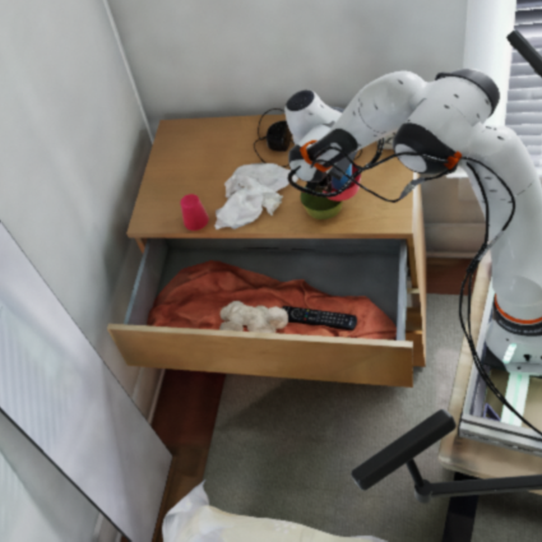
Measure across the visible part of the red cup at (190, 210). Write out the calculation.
Real size ≈ 10.7 cm
Endpoints: (184, 196), (200, 229)
Size in pixels = sqrt((200 - 184)^2 + (229 - 196)^2) = 37 px
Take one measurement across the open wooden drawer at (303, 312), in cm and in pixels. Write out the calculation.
Real size ≈ 78.0 cm
Endpoints: (126, 311), (405, 313)
Size in pixels = sqrt((405 - 126)^2 + (313 - 311)^2) = 279 px
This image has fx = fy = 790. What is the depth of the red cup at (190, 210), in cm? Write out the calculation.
Depth = focal length * real size / size in pixels = 790 * 10.7 / 37 = 228.5 cm
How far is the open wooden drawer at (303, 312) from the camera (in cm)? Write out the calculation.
Depth = focal length * real size / size in pixels = 790 * 78.0 / 279 = 220.9 cm
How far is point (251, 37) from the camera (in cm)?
232.8
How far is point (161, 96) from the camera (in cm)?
259.1
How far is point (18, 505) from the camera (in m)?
1.95
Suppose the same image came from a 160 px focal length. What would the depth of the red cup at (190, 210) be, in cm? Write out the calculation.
Depth = focal length * real size / size in pixels = 160 * 10.7 / 37 = 46.3 cm
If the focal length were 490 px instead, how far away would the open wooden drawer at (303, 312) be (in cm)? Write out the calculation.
Depth = focal length * real size / size in pixels = 490 * 78.0 / 279 = 137.0 cm
